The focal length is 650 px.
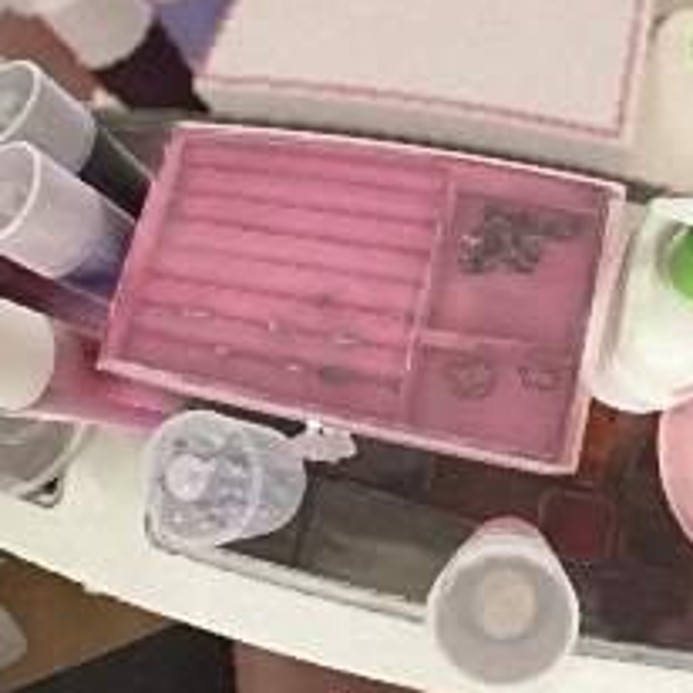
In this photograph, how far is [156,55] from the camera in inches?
11.66

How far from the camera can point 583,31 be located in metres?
0.20

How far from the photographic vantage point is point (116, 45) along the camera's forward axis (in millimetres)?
293

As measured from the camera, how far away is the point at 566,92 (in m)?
0.24

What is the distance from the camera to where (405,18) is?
0.23m

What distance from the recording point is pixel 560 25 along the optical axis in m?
0.20

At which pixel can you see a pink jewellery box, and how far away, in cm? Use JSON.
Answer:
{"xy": [391, 277], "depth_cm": 29.5}

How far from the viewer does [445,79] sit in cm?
25.9
